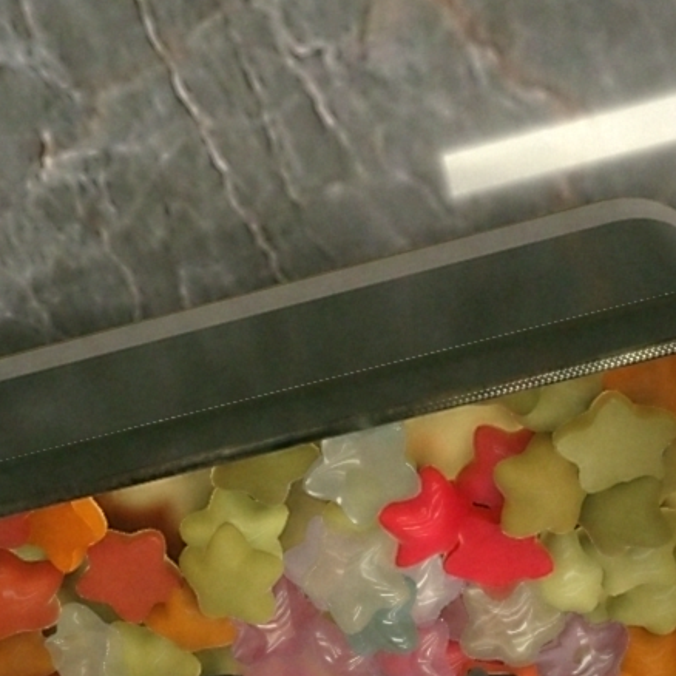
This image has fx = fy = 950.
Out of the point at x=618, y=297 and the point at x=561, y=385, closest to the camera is the point at x=618, y=297.
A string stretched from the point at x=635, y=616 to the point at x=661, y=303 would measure 8.7 centimeters.
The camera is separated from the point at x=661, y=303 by 11.5 centimeters.
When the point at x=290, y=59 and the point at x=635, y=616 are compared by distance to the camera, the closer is the point at x=290, y=59.
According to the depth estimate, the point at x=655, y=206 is 15.5 centimeters from the camera.
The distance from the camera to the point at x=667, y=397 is 15.9 centimeters.
